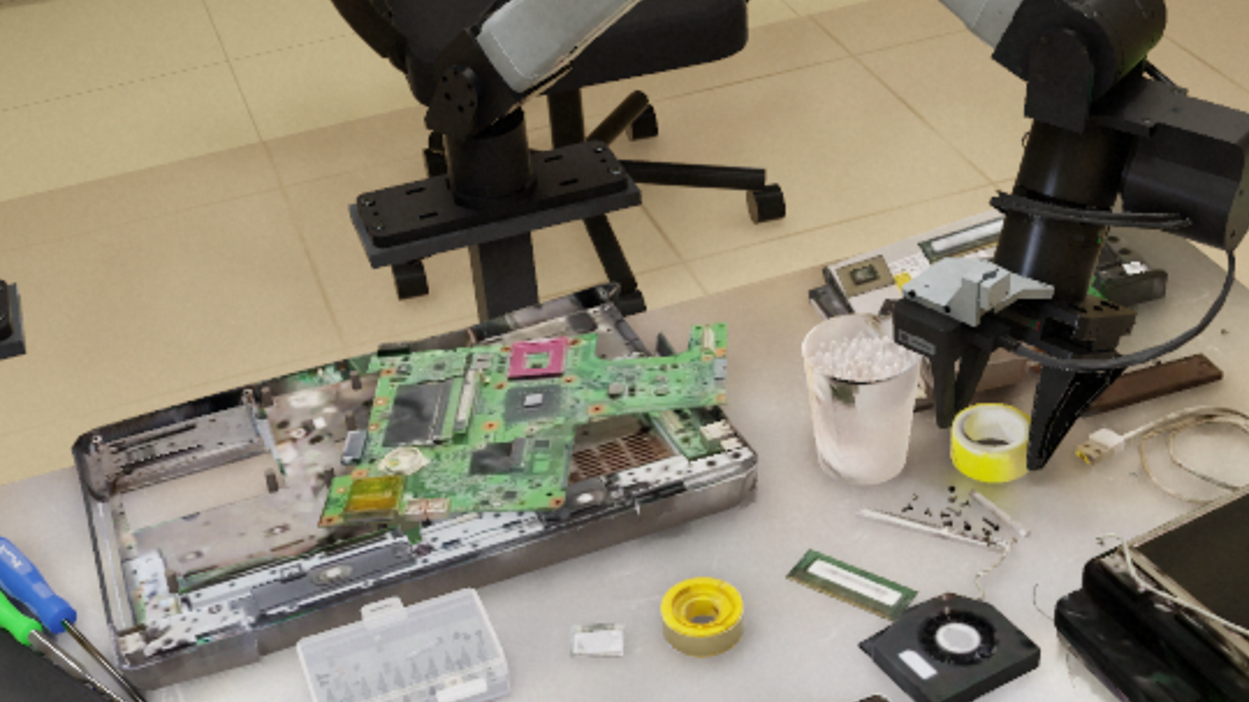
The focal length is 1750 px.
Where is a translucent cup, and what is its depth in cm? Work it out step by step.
Location: (860, 436)
Endpoints: (862, 313), (862, 484)
Apparent size = 484 - 313 = 171 px
True size ≈ 10.1 cm
Depth = focal length * true size / apparent size = 1750 * 10.1 / 171 = 103.4 cm
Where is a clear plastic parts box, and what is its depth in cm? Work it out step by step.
Location: (383, 675)
Endpoints: (310, 690), (493, 631)
Apparent size = sqrt((493 - 310)^2 + (690 - 631)^2) = 192 px
True size ≈ 9.9 cm
Depth = focal length * true size / apparent size = 1750 * 9.9 / 192 = 90.2 cm
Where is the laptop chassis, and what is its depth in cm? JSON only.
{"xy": [304, 580], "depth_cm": 96.9}
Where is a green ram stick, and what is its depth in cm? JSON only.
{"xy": [881, 594], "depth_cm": 96.0}
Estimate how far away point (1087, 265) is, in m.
0.989
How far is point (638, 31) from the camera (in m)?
2.314
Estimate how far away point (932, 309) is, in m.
0.961
